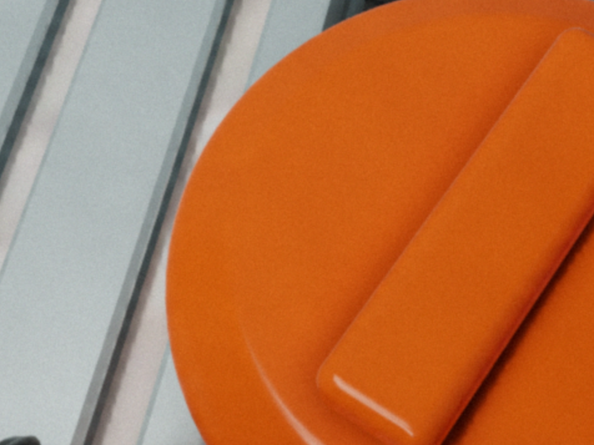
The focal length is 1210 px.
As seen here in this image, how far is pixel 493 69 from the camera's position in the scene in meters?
0.120

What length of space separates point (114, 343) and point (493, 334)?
3.84 inches

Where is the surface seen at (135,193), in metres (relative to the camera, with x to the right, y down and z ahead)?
(-0.026, -0.005, 0.198)

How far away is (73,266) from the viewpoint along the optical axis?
194 millimetres

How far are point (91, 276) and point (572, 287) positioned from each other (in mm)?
102

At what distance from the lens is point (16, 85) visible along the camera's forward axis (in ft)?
0.689

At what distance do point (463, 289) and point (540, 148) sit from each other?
16 millimetres

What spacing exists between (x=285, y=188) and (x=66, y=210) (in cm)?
8.9

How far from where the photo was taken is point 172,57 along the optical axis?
0.685 feet

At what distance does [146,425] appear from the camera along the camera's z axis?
0.182 m

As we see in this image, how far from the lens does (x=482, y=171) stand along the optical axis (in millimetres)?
109

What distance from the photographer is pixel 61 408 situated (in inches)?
7.25

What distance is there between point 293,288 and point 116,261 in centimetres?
8.6

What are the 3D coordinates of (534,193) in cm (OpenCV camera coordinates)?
(2.1, -0.3, 10.8)

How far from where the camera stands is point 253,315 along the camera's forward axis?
0.112 meters

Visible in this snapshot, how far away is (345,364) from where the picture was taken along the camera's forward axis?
0.103 m

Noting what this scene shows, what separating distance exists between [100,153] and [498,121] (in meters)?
0.103

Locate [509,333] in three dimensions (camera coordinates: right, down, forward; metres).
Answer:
(0.018, 0.010, 0.104)
